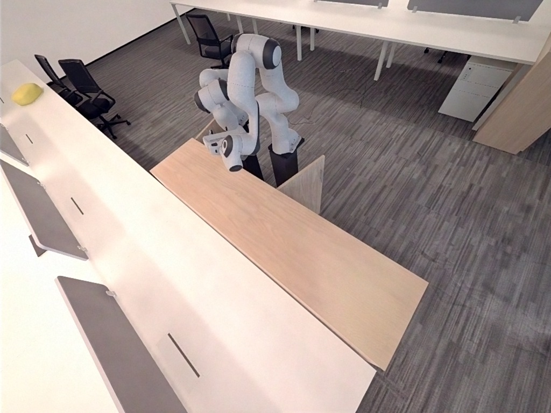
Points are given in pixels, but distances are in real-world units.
1. So how far is the point at [428, 249] from the point at [281, 268]?
About 155cm.
2. Depth difference? the point at [99, 176] vs. the point at [224, 80].
About 72cm.
3. What's the distance to the point at [387, 139] from the camera position?
About 257cm.
4. Please report the distance between the lens and the point at [281, 268].
About 105cm.
5. Can you tell how far the point at [155, 294] is from the camera?
About 122cm.
6. distance from camera to the point at [419, 233]?
About 193cm.
7. Camera-to-point at [428, 249] range?
About 185cm.
